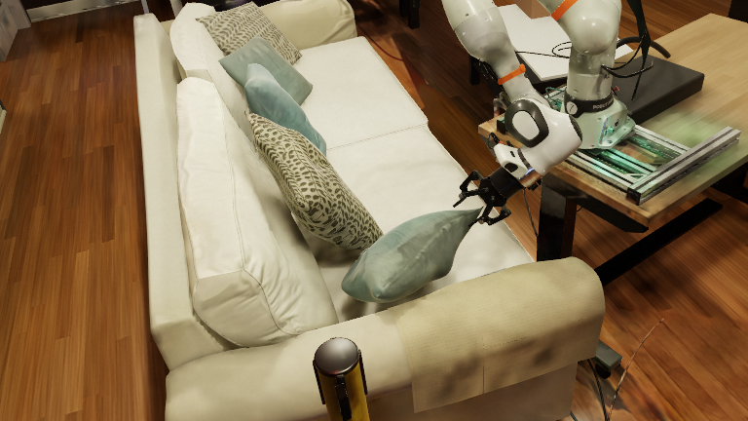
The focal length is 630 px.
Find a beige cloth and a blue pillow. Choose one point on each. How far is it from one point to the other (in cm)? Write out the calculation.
Beige cloth: pixel (523, 301), depth ~ 146.9 cm
Blue pillow: pixel (422, 250), depth ~ 152.4 cm
Offset across the image ~ 25.9 cm
Depth offset = 152.4 - 146.9 = 5.5 cm
Total distance = sqrt(offset across the image**2 + depth offset**2) = sqrt(25.9**2 + 5.5**2) = 26.5 cm
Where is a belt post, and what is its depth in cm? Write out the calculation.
Position in the image: (337, 363)
Edges: (317, 384), (365, 376)
Size in the image = sqrt((365 - 317)**2 + (384 - 376)**2) = 49 px
Real size ~ 7.3 cm
Distance = focal length * real size / size in the image = 630 * 7.3 / 49 = 93.9 cm
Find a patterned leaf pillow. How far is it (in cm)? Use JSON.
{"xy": [309, 179], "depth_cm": 163.2}
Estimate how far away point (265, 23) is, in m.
2.905
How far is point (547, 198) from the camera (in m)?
1.841
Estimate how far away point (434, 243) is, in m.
1.541
